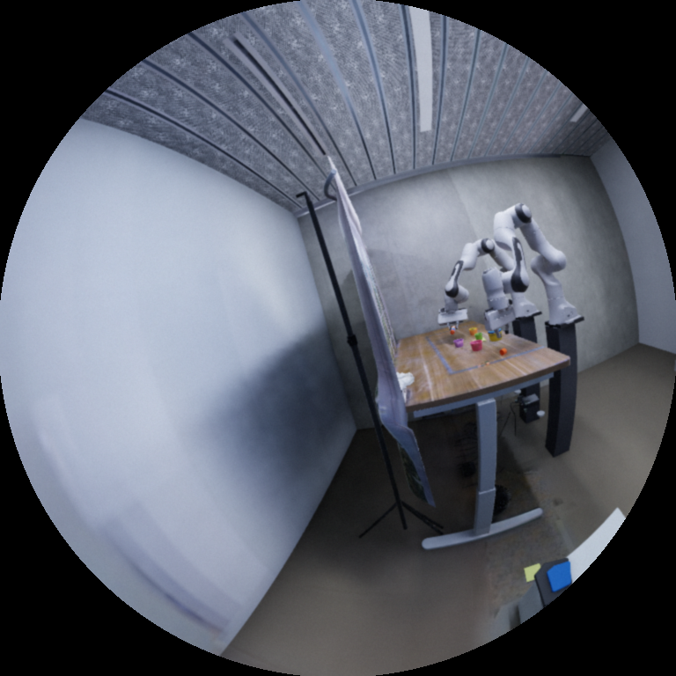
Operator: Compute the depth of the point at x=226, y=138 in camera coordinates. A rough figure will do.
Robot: Maybe 0.9 m.
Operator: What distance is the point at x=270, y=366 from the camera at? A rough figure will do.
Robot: Estimated at 1.4 m.
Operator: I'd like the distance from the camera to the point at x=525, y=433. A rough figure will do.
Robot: 1.3 m.
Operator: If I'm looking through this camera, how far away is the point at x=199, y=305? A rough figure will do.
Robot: 0.9 m from the camera.
